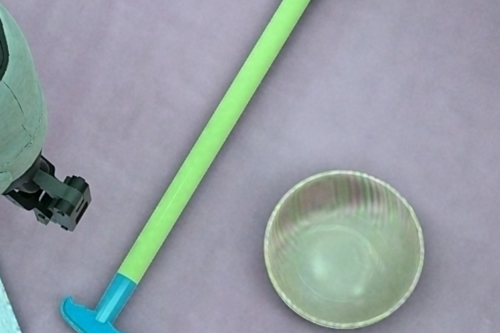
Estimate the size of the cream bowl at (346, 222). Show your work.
True size ≈ 12.0 cm
Opposite edges: (263, 249), (423, 249)
Size in the image = 423 - 263 = 160 px
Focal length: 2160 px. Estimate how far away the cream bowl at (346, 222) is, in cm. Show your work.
Depth = focal length * true size / size in the image = 2160 * 12.0 / 160 = 162.0 cm
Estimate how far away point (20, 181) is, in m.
1.328
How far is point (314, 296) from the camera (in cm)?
166.0
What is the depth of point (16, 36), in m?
1.148
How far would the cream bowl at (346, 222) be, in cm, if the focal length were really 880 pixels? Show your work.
Depth = focal length * true size / size in the image = 880 * 12.0 / 160 = 66.0 cm
